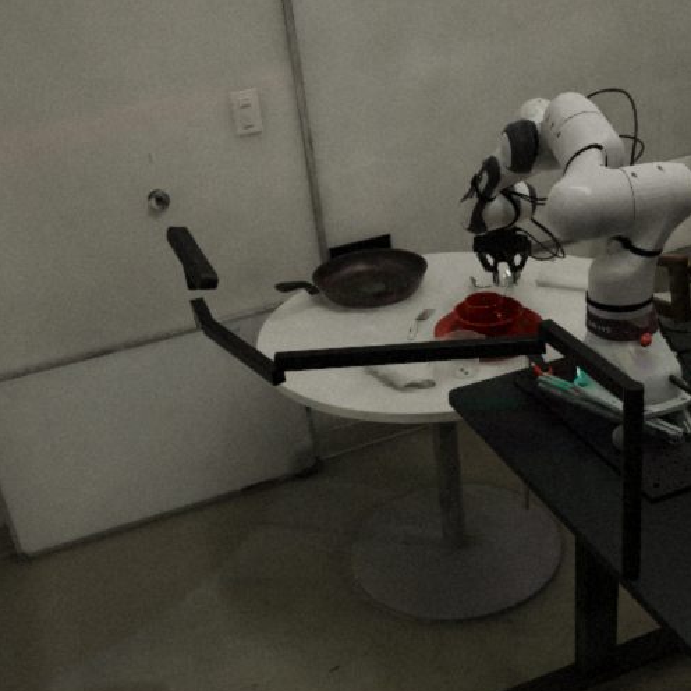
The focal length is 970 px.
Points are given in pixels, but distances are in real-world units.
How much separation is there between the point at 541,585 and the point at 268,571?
0.784 m

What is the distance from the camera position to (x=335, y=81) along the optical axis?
2.824 meters

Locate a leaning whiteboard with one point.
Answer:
[159,420]

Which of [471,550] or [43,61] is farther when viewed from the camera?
[471,550]

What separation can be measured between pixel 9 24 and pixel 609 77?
5.904 ft

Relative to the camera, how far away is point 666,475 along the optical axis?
1535mm

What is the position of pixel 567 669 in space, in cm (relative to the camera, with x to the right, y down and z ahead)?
(51.6, 75.3, 222.4)

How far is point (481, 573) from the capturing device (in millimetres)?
2641

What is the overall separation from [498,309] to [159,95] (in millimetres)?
1129

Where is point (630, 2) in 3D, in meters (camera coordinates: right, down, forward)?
(0.887, -1.068, 3.038)

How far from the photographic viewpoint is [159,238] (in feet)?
9.318

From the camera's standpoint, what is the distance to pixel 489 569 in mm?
2652

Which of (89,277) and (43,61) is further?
(89,277)

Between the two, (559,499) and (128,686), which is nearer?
(559,499)

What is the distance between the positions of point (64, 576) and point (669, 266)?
204.6 centimetres

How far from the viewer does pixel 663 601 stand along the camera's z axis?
130.3 cm

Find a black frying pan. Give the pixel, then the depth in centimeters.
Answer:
(368, 284), 270.3 centimeters

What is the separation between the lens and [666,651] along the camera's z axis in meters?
2.236

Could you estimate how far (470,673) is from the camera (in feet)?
7.727
